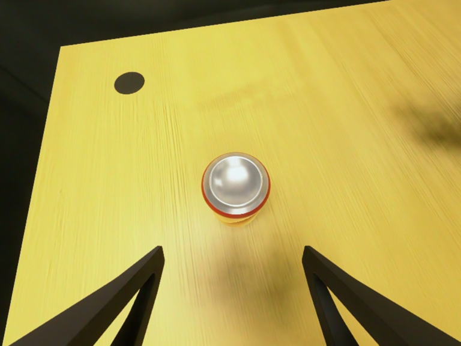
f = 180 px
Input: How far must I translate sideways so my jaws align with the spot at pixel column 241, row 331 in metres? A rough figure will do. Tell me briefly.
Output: 0.01 m to the right, more or less.
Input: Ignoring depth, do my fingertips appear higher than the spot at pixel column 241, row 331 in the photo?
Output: Yep.
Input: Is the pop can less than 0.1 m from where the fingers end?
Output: Yep.
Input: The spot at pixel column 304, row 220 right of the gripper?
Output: Yep.
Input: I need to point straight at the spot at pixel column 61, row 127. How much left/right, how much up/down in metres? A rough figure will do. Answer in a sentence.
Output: I'd say 0.30 m to the left and 0.04 m up.
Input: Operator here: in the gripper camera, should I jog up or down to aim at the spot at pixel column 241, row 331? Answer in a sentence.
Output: I'd say down.
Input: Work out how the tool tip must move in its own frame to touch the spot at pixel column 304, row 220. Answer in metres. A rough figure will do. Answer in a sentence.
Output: In the end effector's own frame, reaching the spot at pixel column 304, row 220 takes a move of 0.10 m to the right, 0.07 m down and 0.12 m forward.
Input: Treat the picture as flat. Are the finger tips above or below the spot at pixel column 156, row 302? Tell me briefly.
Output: The finger tips appear above the spot at pixel column 156, row 302 in the picture.
